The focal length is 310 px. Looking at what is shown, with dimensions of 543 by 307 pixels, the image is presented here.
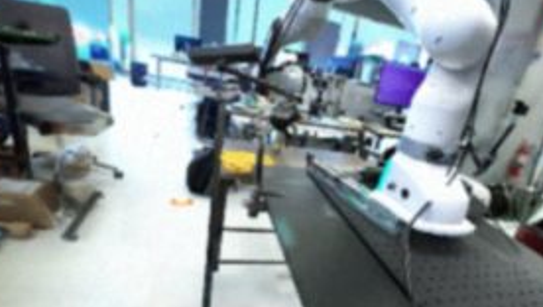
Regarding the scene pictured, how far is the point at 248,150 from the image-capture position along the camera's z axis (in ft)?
4.235

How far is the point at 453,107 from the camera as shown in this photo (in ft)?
1.793

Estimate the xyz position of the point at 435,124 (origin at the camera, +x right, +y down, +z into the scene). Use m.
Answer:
(0.313, -0.049, 0.559)

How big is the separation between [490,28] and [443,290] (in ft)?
1.391

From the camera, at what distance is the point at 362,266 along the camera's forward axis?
0.483 meters

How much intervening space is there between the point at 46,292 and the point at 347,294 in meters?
1.457

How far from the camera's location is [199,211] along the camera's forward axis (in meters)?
2.218

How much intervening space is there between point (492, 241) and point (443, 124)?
0.327 metres

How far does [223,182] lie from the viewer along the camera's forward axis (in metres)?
1.092

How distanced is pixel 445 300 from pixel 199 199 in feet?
7.047

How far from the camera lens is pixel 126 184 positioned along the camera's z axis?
2504mm

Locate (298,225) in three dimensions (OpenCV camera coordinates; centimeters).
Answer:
(5.6, 14.7, 59.7)

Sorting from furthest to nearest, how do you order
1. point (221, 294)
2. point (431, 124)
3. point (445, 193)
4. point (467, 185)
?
1. point (221, 294)
2. point (467, 185)
3. point (431, 124)
4. point (445, 193)

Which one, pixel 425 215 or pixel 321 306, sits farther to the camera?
pixel 425 215

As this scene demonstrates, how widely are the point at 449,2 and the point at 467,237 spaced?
0.461 m

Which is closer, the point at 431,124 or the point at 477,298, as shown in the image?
the point at 477,298

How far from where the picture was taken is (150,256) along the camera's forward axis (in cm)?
166.8

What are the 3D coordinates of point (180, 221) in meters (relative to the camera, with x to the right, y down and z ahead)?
(-0.564, 0.462, 2.057)

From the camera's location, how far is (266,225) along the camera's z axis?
2.139 metres

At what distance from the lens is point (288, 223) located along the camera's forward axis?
60.0 centimetres

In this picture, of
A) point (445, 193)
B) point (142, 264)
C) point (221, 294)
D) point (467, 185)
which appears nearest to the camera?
point (445, 193)

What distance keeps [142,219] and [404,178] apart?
1.823 meters
